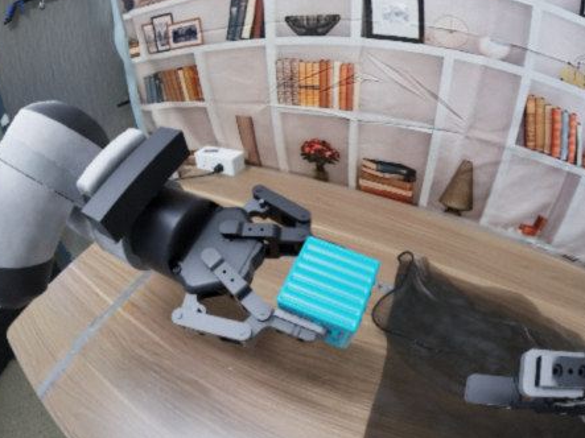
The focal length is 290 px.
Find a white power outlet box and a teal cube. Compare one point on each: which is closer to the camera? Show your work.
White power outlet box: pixel (209, 157), depth ≈ 72.7 cm
Teal cube: pixel (344, 289), depth ≈ 18.6 cm
Depths: 18.6 < 72.7
Closer: teal cube
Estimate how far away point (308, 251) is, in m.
0.20
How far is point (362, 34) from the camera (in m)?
0.44
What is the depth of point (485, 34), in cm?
35.5
